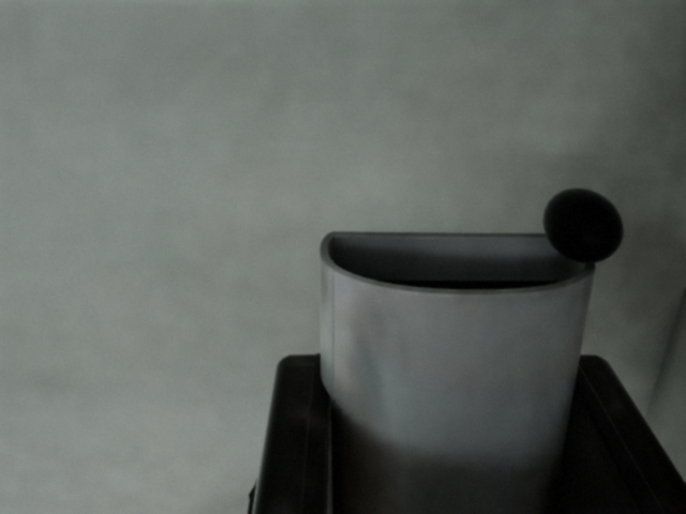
range to the point at (x=258, y=352) = 17.7 centimeters
the point at (x=233, y=127) camera range = 15.3 centimeters
the point at (x=376, y=467) or the point at (x=198, y=48) farther away = The point at (x=198, y=48)
farther from lens, the point at (x=276, y=361) or the point at (x=329, y=235) = The point at (x=276, y=361)
distance the point at (x=547, y=130) to the point at (x=376, y=467) = 11.0 centimeters
depth reading for the point at (x=547, y=130) = 15.6 centimeters
